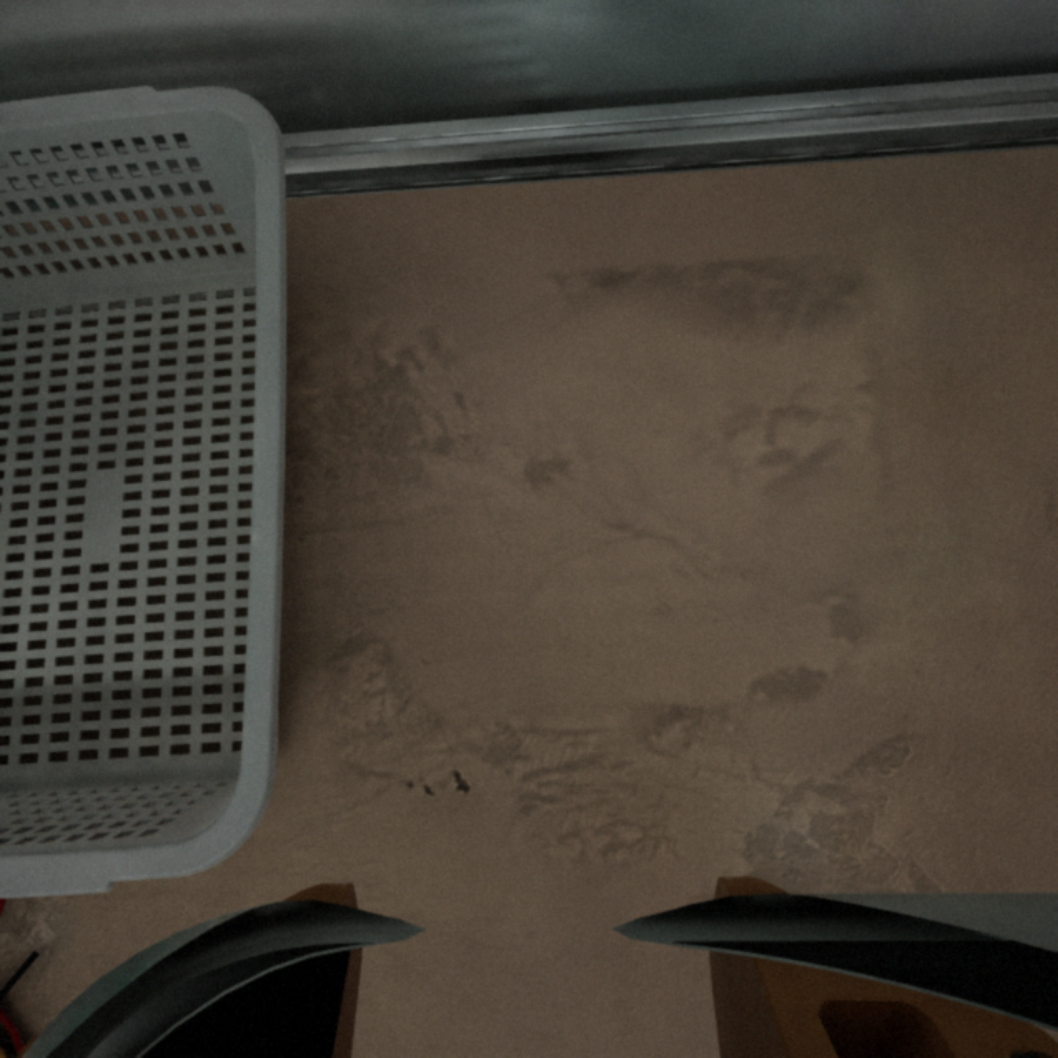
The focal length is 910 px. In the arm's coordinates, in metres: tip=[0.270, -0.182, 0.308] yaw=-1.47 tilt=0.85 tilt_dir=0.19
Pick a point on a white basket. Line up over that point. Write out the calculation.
White basket: pixel (236, 174)
Where the gripper would land: (602, 795)
Offset right in the image ~ -0.175 m
Offset up in the image ~ 0.300 m
Image right, in the arm's axes = (cos(yaw), sin(yaw)) = (cos(-1.47), sin(-1.47)) = (0.101, -0.995)
Image up, in the arm's axes = (-sin(yaw), cos(yaw)) = (0.995, 0.101)
Move = offset right * image right + offset up * image up = -0.175 * (0.101, -0.995) + 0.300 * (0.995, 0.101) = (0.281, 0.204) m
New position = tip + move = (0.270, -0.182) + (0.281, 0.204) = (0.551, 0.022) m
Length of the move = sqrt(0.281**2 + 0.204**2) = 0.347 m
Lined up before the move (within 0.02 m)? 0.347 >= 0.02, so no
